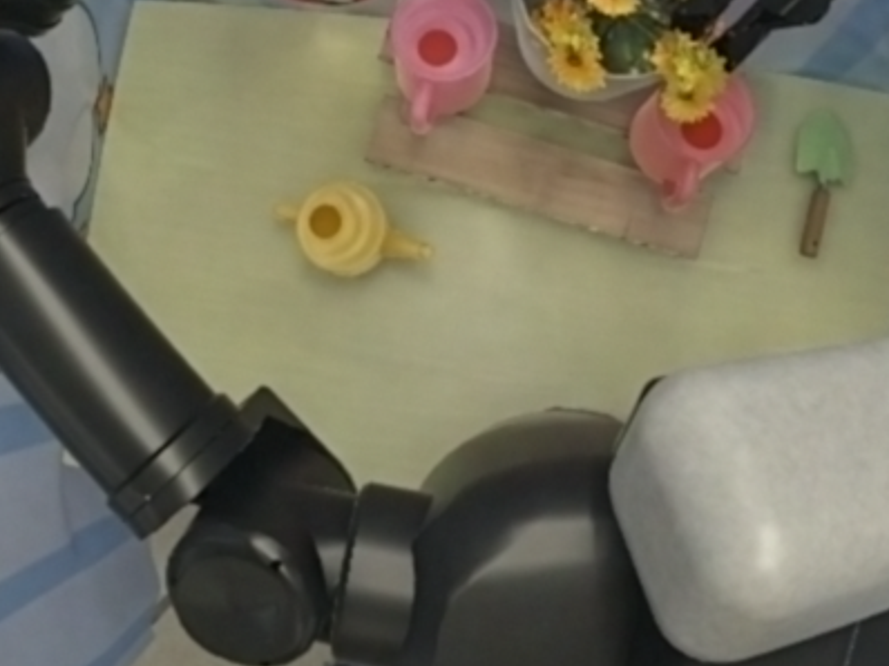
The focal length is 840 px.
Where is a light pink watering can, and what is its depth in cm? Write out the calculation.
Location: (434, 74)
Endpoints: (393, 49), (498, 28)
Size in the image = √((498 - 393)² + (49 - 28)²) = 107 px
Real size ≈ 9.7 cm
Distance from the camera = focal length × real size / size in the image = 840 × 9.7 / 107 = 76.1 cm
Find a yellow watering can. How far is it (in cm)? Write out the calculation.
Location: (365, 233)
Endpoints: (320, 267), (379, 201)
Size in the image = √((379 - 320)² + (267 - 201)²) = 89 px
Real size ≈ 9.3 cm
Distance from the camera = focal length × real size / size in the image = 840 × 9.3 / 89 = 87.8 cm
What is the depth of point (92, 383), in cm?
37.5
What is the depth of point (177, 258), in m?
0.962
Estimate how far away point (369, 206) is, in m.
0.869
